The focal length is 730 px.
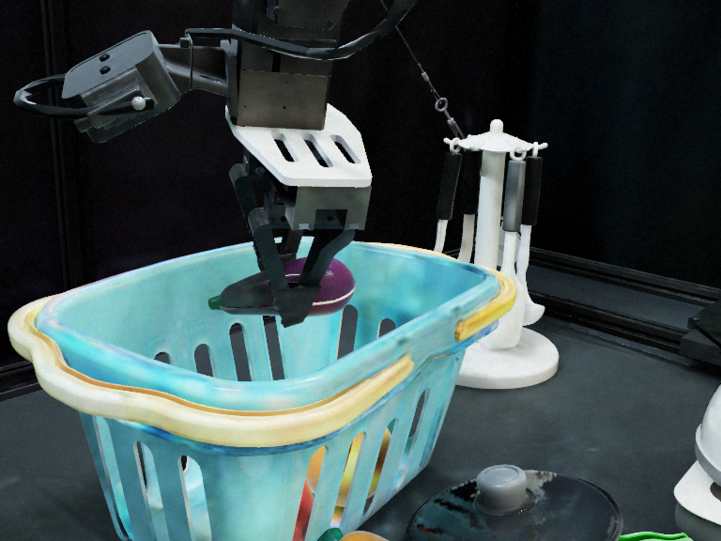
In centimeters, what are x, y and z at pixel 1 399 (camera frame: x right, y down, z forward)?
(-27.1, 9.8, 54.8)

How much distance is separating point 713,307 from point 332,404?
0.547 meters

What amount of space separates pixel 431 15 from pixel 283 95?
53.6 centimetres

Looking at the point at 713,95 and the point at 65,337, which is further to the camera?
the point at 713,95

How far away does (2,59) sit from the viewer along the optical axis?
51.9cm

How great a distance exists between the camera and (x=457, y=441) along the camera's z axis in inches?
20.09

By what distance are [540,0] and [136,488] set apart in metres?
0.804

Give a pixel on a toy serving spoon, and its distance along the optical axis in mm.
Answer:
(469,161), 640 mm

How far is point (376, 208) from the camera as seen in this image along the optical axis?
2.760ft

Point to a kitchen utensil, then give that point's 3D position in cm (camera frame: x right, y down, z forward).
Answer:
(499, 337), at (12.0, 5.8, 62.5)

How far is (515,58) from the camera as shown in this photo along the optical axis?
93.4cm

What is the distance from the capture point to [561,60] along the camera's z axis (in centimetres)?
91.6

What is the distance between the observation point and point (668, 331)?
2.254 feet

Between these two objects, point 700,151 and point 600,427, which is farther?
point 700,151

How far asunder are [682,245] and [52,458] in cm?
74.4

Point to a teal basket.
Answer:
[186, 413]

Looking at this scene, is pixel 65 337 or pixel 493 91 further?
pixel 493 91

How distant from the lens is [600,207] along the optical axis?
3.064 feet

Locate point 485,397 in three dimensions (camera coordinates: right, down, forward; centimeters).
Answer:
(10.0, 10.2, 57.9)

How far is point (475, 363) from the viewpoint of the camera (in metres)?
0.609
